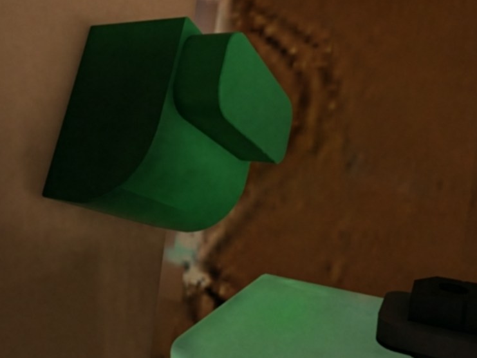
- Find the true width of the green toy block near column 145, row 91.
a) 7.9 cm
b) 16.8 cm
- a
